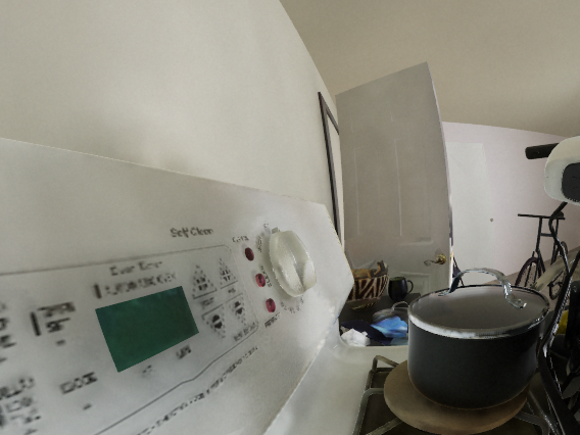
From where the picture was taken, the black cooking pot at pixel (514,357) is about 6.9 in away.
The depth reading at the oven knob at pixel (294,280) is 7.9 in.
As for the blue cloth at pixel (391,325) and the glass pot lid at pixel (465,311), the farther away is the blue cloth.
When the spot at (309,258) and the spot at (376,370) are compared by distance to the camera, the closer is the spot at (309,258).
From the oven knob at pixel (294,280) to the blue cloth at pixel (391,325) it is 35.1 in.
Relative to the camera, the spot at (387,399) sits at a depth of 10.1 in.
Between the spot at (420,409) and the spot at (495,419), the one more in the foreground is the spot at (495,419).
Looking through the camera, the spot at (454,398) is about 7.9 in away.
